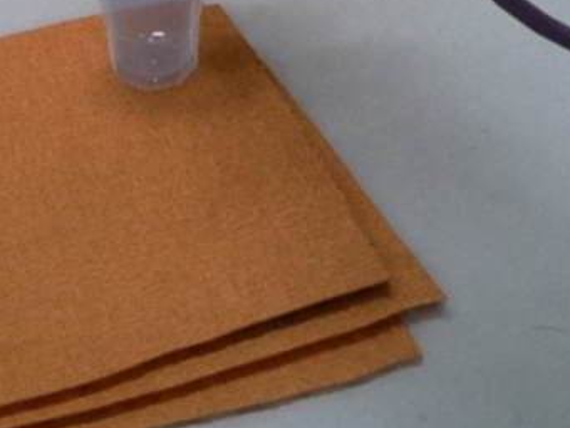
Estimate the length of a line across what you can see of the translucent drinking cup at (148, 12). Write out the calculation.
Real size ≈ 7.2 cm
Endpoints: (100, 8), (199, 18)
Size in pixels = √((199 - 100)² + (18 - 8)²) = 100 px
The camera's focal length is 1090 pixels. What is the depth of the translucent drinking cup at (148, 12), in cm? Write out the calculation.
Depth = focal length · real size / size in pixels = 1090 · 7.2 / 100 = 78.5 cm
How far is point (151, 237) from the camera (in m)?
0.689
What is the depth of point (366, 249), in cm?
64.8
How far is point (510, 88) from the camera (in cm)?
81.4
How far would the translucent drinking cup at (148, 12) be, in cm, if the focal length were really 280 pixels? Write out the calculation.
Depth = focal length · real size / size in pixels = 280 · 7.2 / 100 = 20.2 cm
